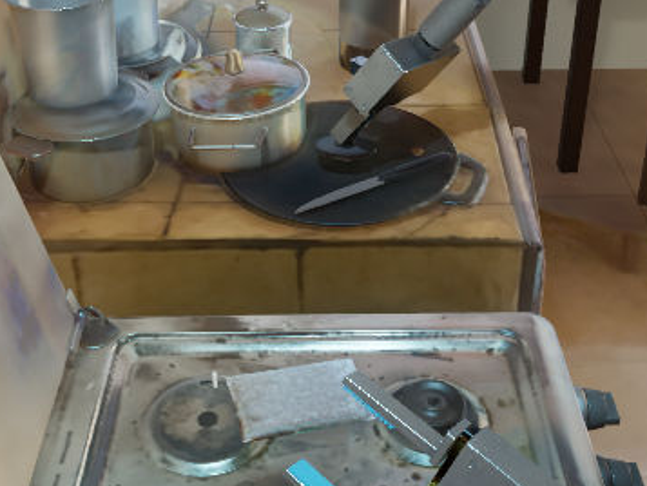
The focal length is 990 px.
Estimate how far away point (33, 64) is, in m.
1.225
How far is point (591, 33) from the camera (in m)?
2.881
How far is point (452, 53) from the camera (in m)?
1.228
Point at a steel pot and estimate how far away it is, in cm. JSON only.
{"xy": [198, 138], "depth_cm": 127.5}
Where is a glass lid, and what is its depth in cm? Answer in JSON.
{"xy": [267, 73], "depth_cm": 131.5}
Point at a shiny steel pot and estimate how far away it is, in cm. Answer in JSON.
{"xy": [57, 58], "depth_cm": 121.1}
